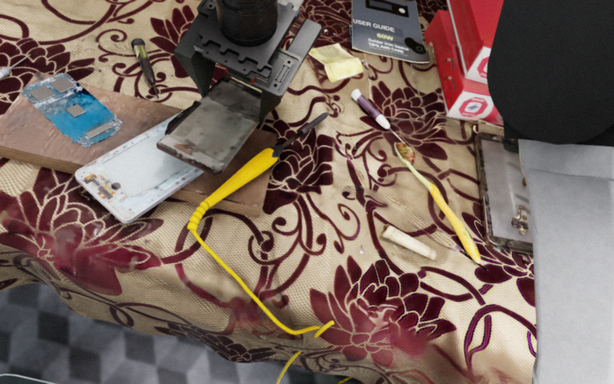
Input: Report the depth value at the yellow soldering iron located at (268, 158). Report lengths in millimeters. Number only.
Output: 549
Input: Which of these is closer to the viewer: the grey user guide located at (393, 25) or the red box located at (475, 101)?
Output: red box
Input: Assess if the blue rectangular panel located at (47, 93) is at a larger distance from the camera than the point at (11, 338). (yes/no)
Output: no
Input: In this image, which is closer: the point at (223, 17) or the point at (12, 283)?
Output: point at (223, 17)
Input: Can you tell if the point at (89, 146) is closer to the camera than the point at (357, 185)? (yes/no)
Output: yes
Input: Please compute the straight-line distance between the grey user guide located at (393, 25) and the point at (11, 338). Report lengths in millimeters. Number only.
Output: 987
